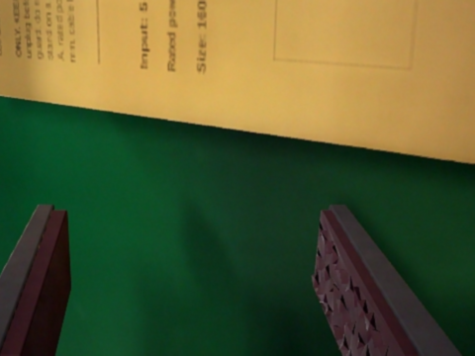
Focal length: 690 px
Input: For the next grasp on the surface at (25, 104), shift left or shift right?
Output: left
Input: Give me the side offset to the surface at (420, 206), measured from the fingertips. Use meters.
Output: right by 0.078 m
Input: How far does the surface at (420, 206) lie from the point of view of this shot in meters?
Output: roughly 0.223 m
Input: Would the gripper still be short of the surface at (25, 104) after advancing 0.3 m in the direction it points? (Y/N)
Output: N
